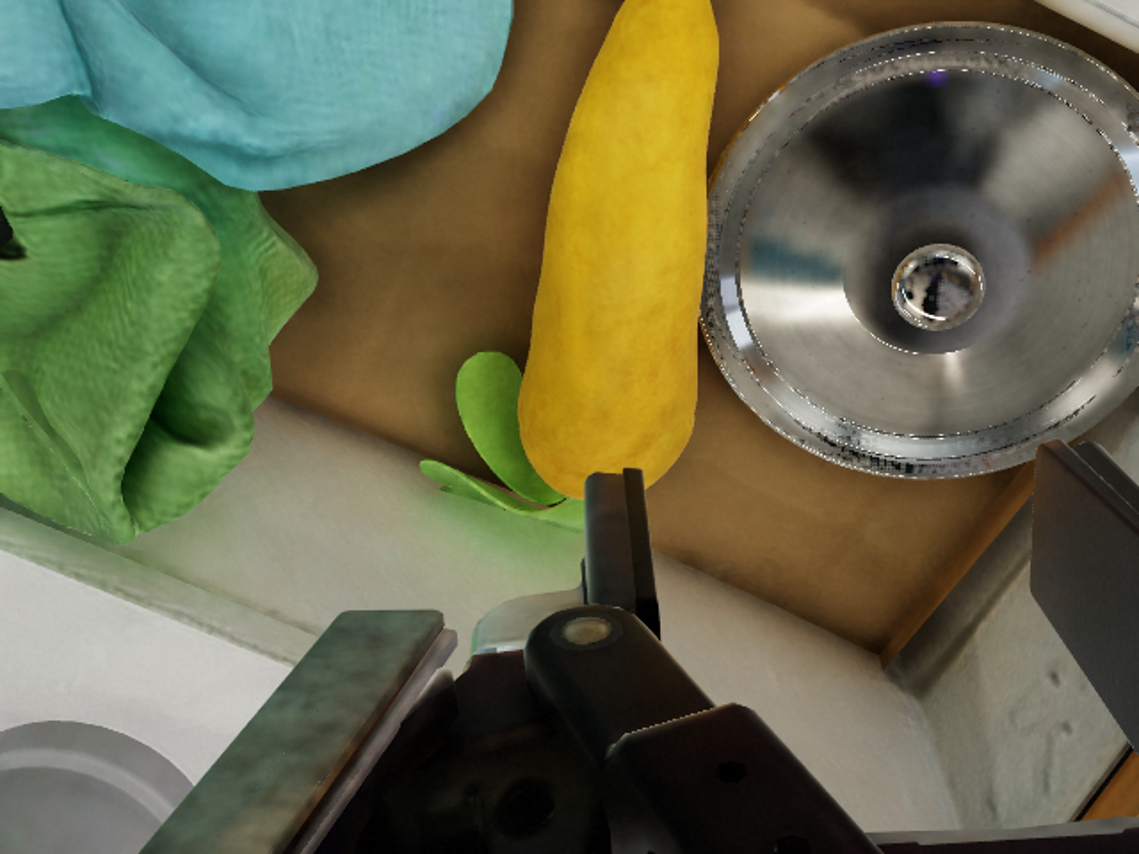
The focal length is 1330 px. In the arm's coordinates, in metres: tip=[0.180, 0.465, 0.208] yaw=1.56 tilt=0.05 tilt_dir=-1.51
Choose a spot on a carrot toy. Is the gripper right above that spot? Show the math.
Carrot toy: pixel (650, 137)
Spot straight below the gripper: (755, 265)
Error right in the picture ≈ -0.021 m
Error up in the picture ≈ 0.033 m
Picture right, in the arm's axes = (cos(yaw), sin(yaw)) = (cos(1.56), sin(1.56)) = (0.011, 1.000)
Picture up, in the arm's axes = (-sin(yaw), cos(yaw)) = (-1.000, 0.011)
Move = error right × picture right + error up × picture up = -0.021 × (0.011, 1.000) + 0.033 × (-1.000, 0.011) = (-0.033, -0.021) m
Goal = tip + move = (0.180, 0.465) + (-0.033, -0.021) = (0.147, 0.444) m
Distance to move = √((-0.033)² + (-0.021)²) = 0.039 m
Lined up (within 0.02 m)? 0.039 ≥ 0.02, so no
